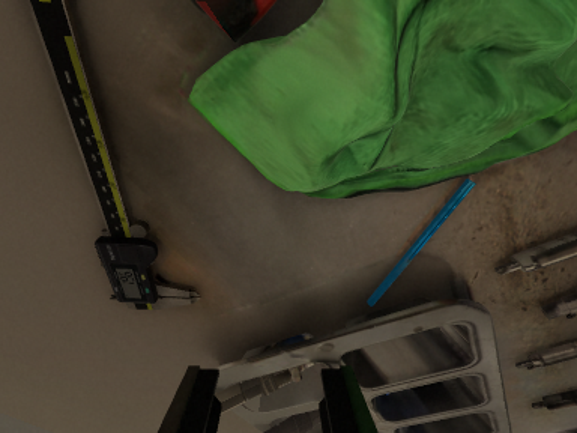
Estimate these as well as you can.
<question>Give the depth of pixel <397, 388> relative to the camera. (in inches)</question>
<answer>about 9.6 in</answer>
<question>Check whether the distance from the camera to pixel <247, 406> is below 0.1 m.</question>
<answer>no</answer>
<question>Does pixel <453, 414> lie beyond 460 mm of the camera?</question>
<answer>no</answer>
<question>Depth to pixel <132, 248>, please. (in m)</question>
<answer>about 0.178 m</answer>
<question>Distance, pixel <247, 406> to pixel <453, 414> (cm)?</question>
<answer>about 20.1 cm</answer>
